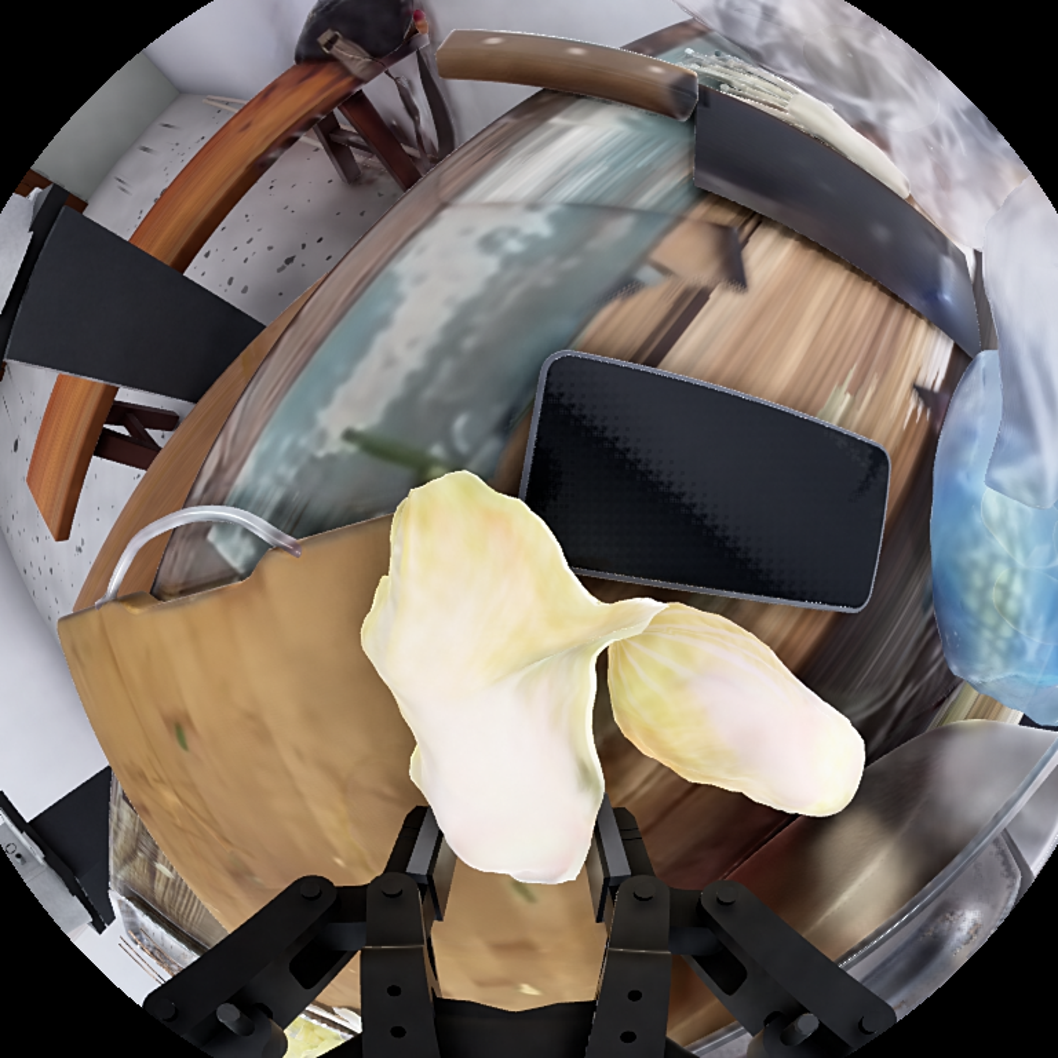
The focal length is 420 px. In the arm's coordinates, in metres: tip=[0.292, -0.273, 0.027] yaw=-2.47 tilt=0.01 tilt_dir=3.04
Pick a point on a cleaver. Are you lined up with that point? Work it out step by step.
Cleaver: pixel (890, 241)
Where the gripper would land: (521, 792)
Offset right in the picture ≈ 0.186 m
Offset up in the picture ≈ 0.232 m
Picture right, in the arm's axes = (cos(yaw), sin(yaw)) = (cos(-2.47), sin(-2.47)) = (-0.783, -0.622)
Picture up, in the arm's axes = (-sin(yaw), cos(yaw)) = (0.622, -0.783)
Move = offset right · picture right + offset up · picture up = 0.186 · (-0.783, -0.622) + 0.232 · (0.622, -0.783) = (-0.001, -0.297) m
New position = tip + move = (0.292, -0.273) + (-0.001, -0.297) = (0.291, -0.570) m
Length of the move = √((-0.001)² + (-0.297)²) = 0.297 m
Lined up (within 0.02 m)? 0.297 ≥ 0.02, so no
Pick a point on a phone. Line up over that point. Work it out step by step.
Phone: pixel (630, 444)
Where the gripper would land: (521, 792)
Offset right in the picture ≈ 0.035 m
Offset up in the picture ≈ 0.114 m
Picture right, in the arm's axes = (cos(yaw), sin(yaw)) = (cos(-2.47), sin(-2.47)) = (-0.783, -0.622)
Picture up, in the arm's axes = (-sin(yaw), cos(yaw)) = (0.622, -0.783)
Move = offset right · picture right + offset up · picture up = 0.035 · (-0.783, -0.622) + 0.114 · (0.622, -0.783) = (0.044, -0.111) m
New position = tip + move = (0.292, -0.273) + (0.044, -0.111) = (0.336, -0.384) m
Length of the move = √(0.044² + (-0.111)²) = 0.119 m
Lined up to begin with (within 0.02 m)? 0.119 ≥ 0.02, so no
